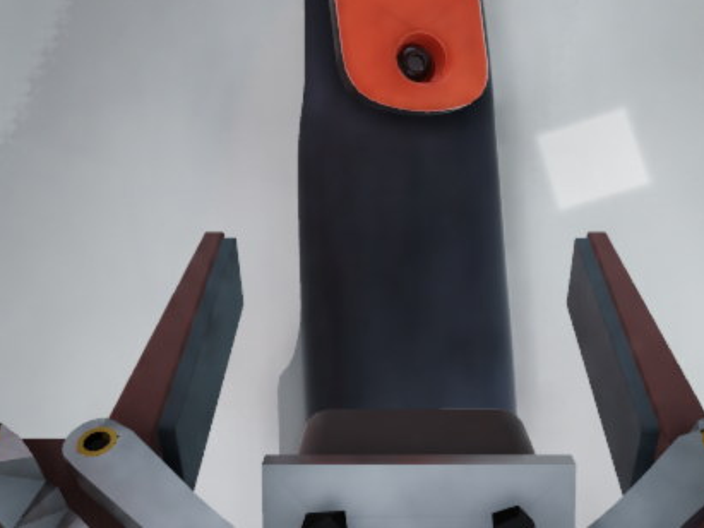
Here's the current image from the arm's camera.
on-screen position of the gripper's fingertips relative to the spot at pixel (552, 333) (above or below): Above.
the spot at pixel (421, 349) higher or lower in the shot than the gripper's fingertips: Lower.
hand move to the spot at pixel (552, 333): Right: 4.9 centimeters, then down: 6.1 centimeters, then forward: 3.9 centimeters.
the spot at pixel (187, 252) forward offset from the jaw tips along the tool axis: 8.5 centimeters.
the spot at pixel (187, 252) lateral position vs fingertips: Left: 8.1 centimeters.
